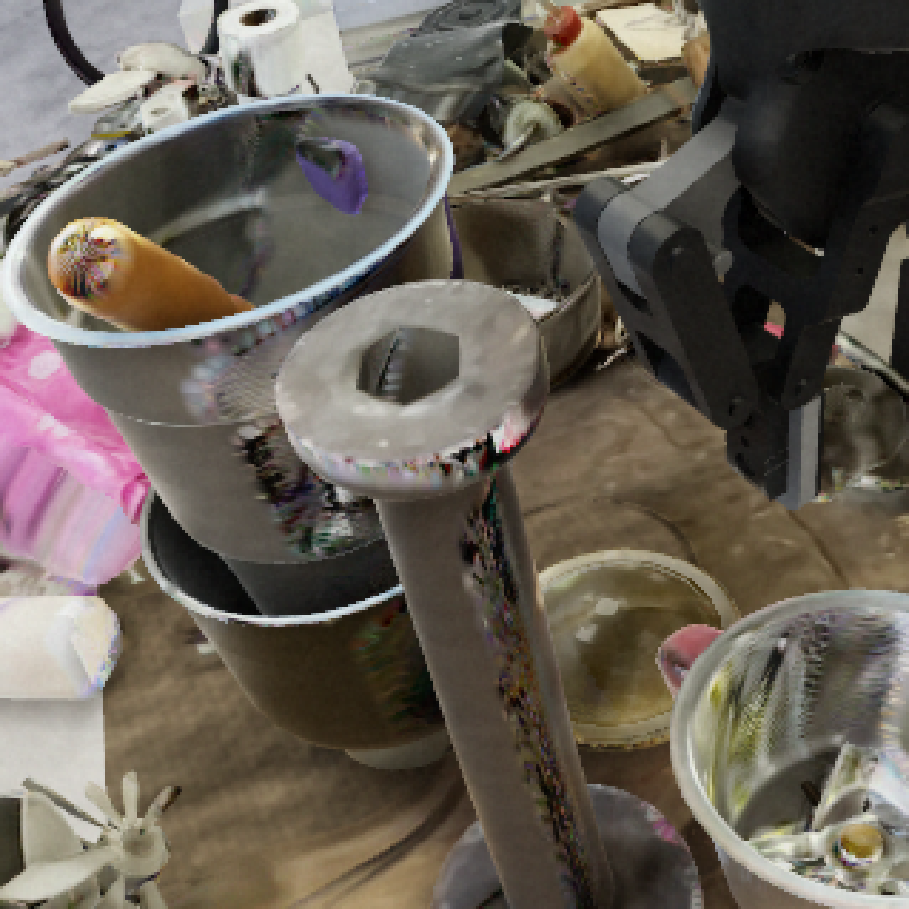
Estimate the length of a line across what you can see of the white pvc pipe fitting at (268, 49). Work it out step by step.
Physical size ≈ 4.8 cm
Edge pixels: (222, 57), (304, 43)
Size in pixels = √((304 − 222)² + (57 − 43)²) = 83 px
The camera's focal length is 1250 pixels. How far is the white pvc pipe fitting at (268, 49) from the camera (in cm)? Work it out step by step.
Depth = focal length × physical size ÷ size in pixels = 1250 × 4.8 ÷ 83 = 72.3 cm
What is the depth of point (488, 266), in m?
0.772
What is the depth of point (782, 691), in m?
0.425
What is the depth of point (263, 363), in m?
0.353
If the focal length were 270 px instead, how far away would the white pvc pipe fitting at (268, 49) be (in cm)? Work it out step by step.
Depth = focal length × physical size ÷ size in pixels = 270 × 4.8 ÷ 83 = 15.6 cm
